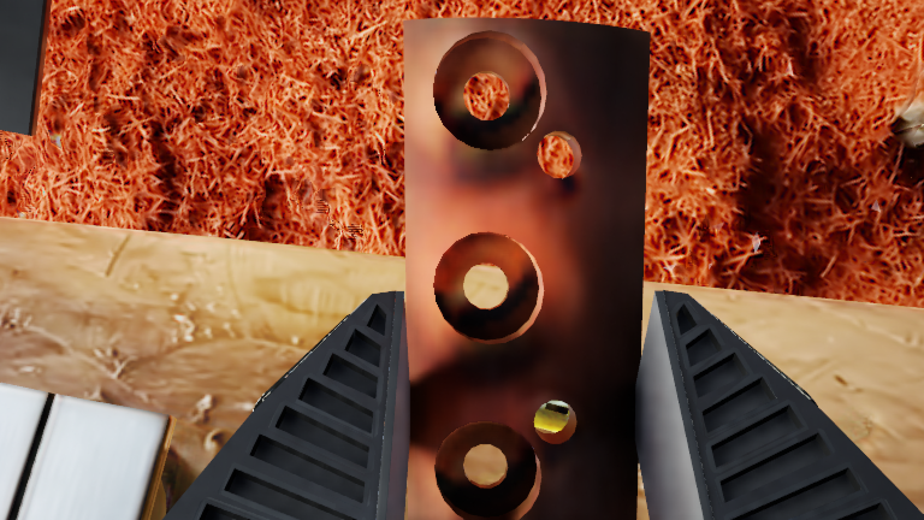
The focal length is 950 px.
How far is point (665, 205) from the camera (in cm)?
93.0
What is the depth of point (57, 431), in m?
0.307
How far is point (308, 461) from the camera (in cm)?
11.0
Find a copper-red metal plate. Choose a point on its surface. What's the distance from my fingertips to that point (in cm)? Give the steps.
Where the fingertips would meet: pixel (524, 355), depth ≈ 13.7 cm
Copper-red metal plate: pixel (460, 364), depth ≈ 13.8 cm
Ahead = object depth - fingertip depth = 13.8 - 13.7 = 0.1 cm
Right of the fingertips ≈ -0.9 cm
Down from the fingertips ≈ 0.1 cm
Total distance = √(ahead² + right² + down²) = √(0.1² + (-0.9)² + 0.1²) = 0.9 cm
